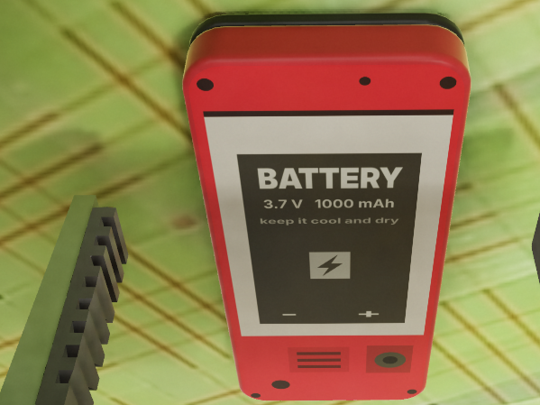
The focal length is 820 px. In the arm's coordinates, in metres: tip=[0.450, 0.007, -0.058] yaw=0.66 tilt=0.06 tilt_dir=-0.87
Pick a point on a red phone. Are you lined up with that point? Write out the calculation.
Red phone: pixel (356, 142)
Spot straight below the gripper: (328, 183)
Offset right in the picture ≈ 0.005 m
Offset up in the picture ≈ 0.010 m
Picture right, in the arm's axes = (cos(yaw), sin(yaw)) = (cos(0.66), sin(0.66)) = (0.790, 0.613)
Picture up, in the arm's axes = (-sin(yaw), cos(yaw)) = (-0.613, 0.790)
Move = offset right × picture right + offset up × picture up = 0.005 × (0.790, 0.613) + 0.010 × (-0.613, 0.790) = (-0.002, 0.011) m
New position = tip + move = (0.450, 0.007) + (-0.002, 0.011) = (0.448, 0.018) m
Length of the move = √((-0.002)² + 0.011²) = 0.011 m
Lined up (within 0.02 m)? 0.011 < 0.02, so yes
